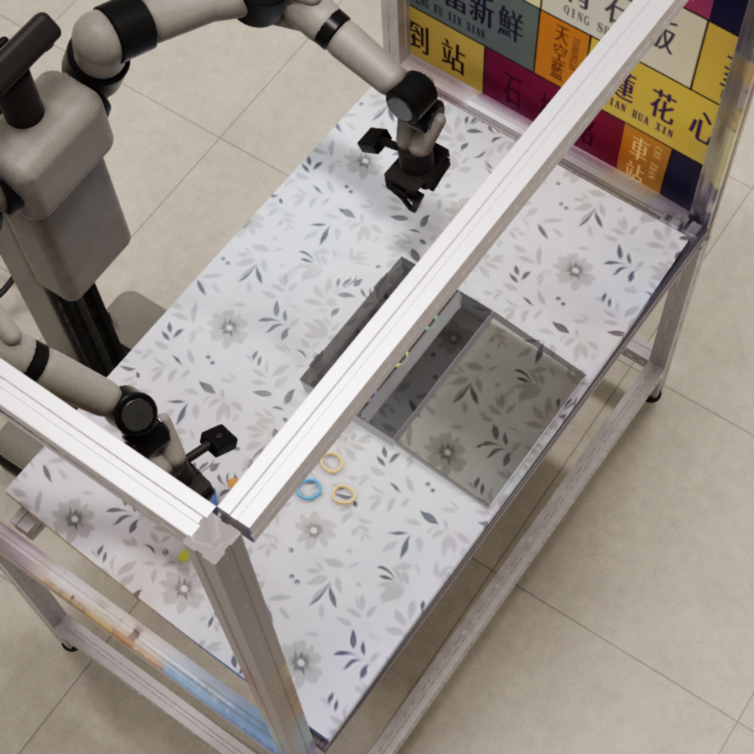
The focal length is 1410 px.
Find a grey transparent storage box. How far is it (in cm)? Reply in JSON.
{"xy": [446, 406], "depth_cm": 238.9}
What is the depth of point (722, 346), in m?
3.312
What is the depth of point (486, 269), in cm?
253.3
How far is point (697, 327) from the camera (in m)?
3.335
